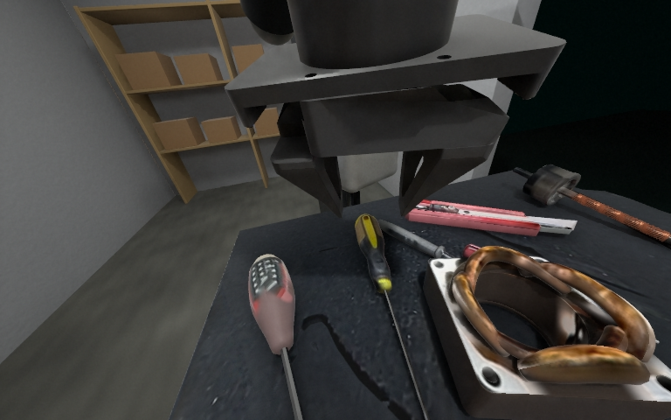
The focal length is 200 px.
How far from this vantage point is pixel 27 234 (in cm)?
107.8

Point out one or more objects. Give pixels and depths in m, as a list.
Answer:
- square metal stator housing [617,368]: 0.075 m
- yellow black screwdriver [369,241]: 0.197 m
- red utility knife [460,216]: 0.231 m
- motor component [549,178]: 0.237 m

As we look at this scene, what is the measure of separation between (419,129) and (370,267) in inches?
5.25

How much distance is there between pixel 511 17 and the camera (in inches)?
26.75

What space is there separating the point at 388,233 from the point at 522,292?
121 mm

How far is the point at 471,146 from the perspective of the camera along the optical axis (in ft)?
0.239

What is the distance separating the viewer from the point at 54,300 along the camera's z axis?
112.8 centimetres

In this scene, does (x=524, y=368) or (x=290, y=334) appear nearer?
(x=524, y=368)

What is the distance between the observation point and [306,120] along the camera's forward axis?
0.071 m

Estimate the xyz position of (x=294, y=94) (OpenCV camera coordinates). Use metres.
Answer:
(-0.013, -0.037, 0.065)

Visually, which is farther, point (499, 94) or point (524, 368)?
point (499, 94)

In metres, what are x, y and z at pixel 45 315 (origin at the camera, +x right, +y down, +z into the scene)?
(-1.567, 0.570, 1.080)

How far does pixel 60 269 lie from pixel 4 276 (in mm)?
221

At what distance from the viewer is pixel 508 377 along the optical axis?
90 mm

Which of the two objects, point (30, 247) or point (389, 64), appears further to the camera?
point (30, 247)

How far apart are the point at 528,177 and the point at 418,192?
0.270m

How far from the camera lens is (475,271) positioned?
0.402 ft

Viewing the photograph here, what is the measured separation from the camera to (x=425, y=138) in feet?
0.240
